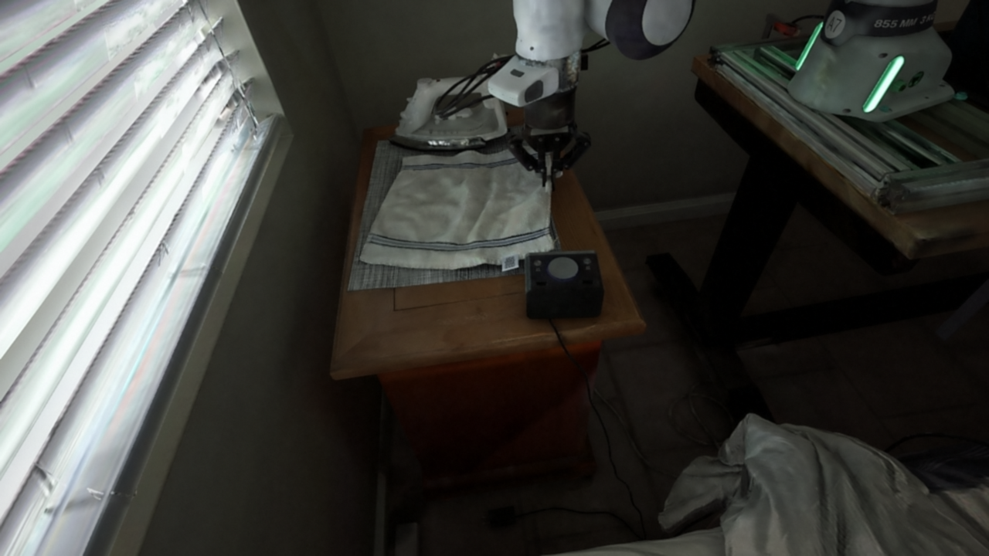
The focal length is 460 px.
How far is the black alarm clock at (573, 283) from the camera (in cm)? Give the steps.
Physical span ≈ 9.8 cm
Opposite edges: (525, 285), (603, 283)
Span in the image = √((603 − 525)² + (285 − 283)²) = 78 px
Distance from the camera = focal length × physical span ÷ span in the image = 460 × 9.8 ÷ 78 = 57.8 cm
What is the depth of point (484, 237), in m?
0.736
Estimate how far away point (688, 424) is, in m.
1.153
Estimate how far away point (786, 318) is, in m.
1.212
